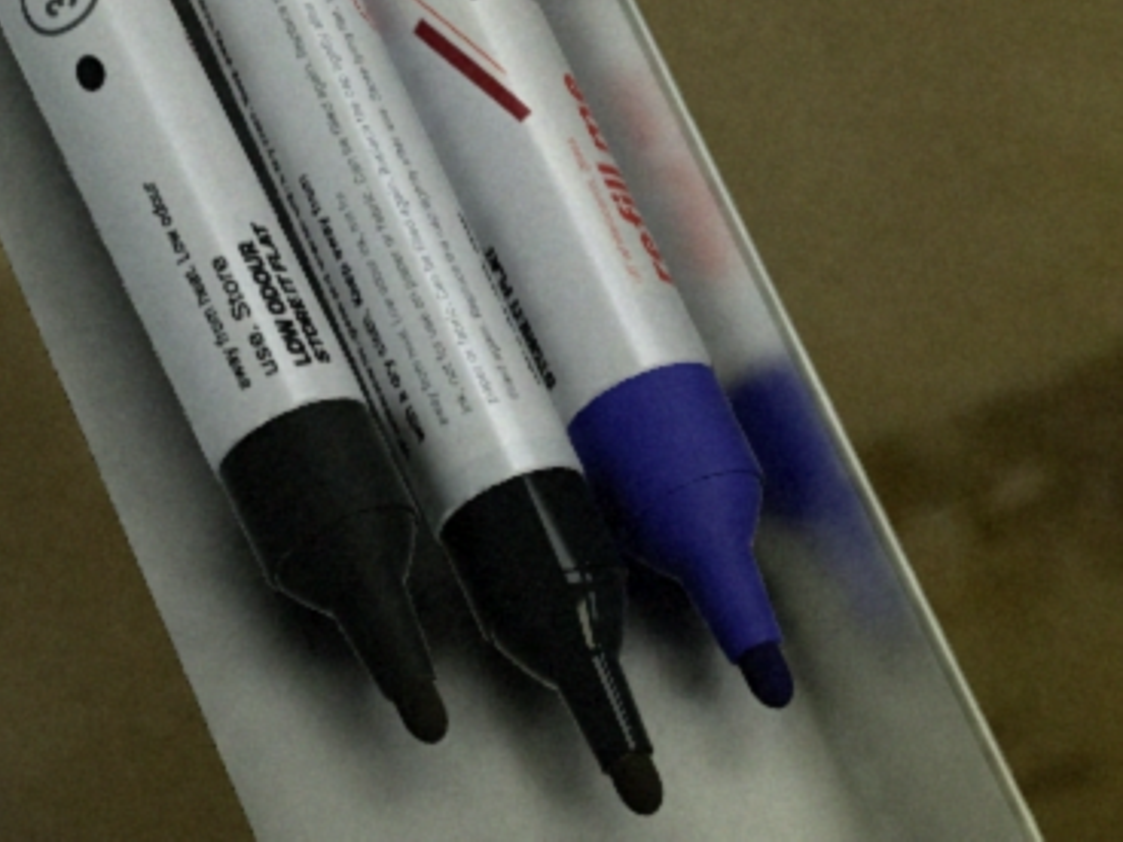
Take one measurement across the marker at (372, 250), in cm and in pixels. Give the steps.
Real size ≈ 1.5 cm
Edge pixels: (318, 276), (460, 209)
Size in the image = √((460 - 318)² + (276 - 209)²) = 157 px
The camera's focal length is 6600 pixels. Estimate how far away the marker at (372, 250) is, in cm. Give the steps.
Depth = focal length × real size / size in the image = 6600 × 1.5 / 157 = 63.1 cm
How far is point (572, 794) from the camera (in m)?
0.609
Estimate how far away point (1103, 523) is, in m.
1.495
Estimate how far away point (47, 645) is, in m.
1.505
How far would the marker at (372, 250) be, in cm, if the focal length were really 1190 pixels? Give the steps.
Depth = focal length × real size / size in the image = 1190 × 1.5 / 157 = 11.4 cm
